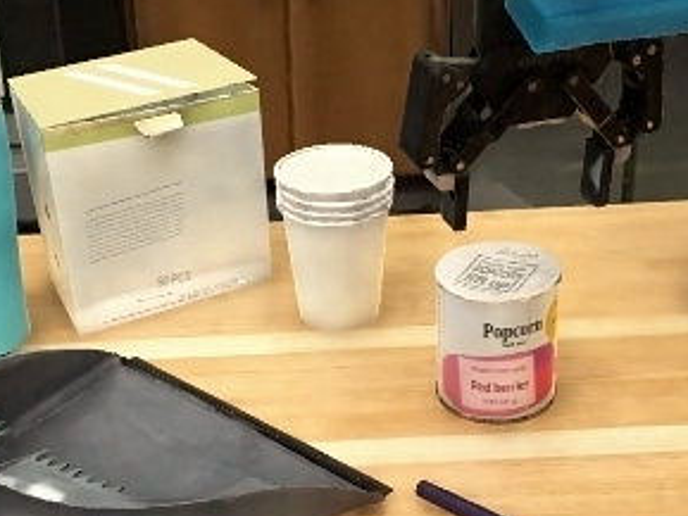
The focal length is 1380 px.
Of the surface at (563, 334) and the grey dustpan at pixel (86, 514), the one nearer the lens is the grey dustpan at pixel (86, 514).
Measured from the camera, the farther of the surface at (558, 82) and the surface at (122, 70) is the surface at (122, 70).
Of the lidded box at pixel (177, 143) and the surface at (151, 507), the more distant from the viewpoint is the lidded box at pixel (177, 143).
For the surface at (422, 58) versus the surface at (651, 217), the deeper object is the surface at (651, 217).
The range from the camera to the surface at (217, 312) is ninety-eight centimetres.
The actual distance between the surface at (122, 70) and the grey dustpan at pixel (86, 514) is close to forty centimetres.
